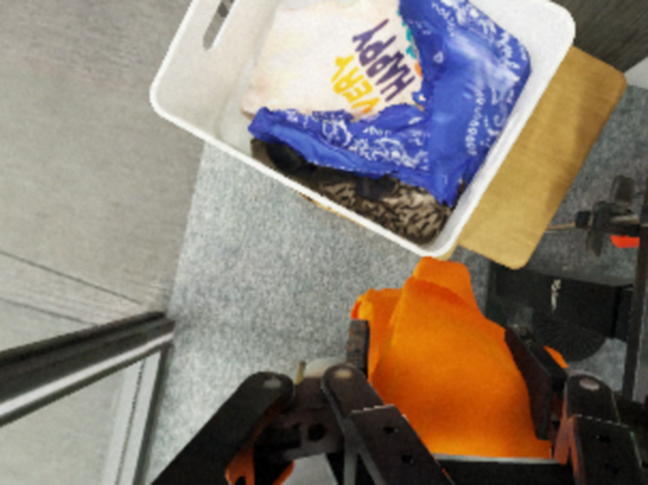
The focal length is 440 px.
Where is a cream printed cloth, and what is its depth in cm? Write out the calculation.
Pixel: (347, 60)
Opposite edges: (316, 4), (333, 108)
Size in pixels = sqrt((333 - 316)**2 + (108 - 4)**2) = 105 px
Physical size ~ 12.7 cm
Depth = focal length * physical size / size in pixels = 440 * 12.7 / 105 = 53.2 cm
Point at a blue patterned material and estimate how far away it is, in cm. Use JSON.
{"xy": [473, 80], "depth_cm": 49.9}
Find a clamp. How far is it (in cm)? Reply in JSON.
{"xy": [606, 216], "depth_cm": 50.1}
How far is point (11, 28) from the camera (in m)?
1.324
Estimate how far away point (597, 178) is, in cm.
126.7
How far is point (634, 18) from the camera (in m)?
0.733
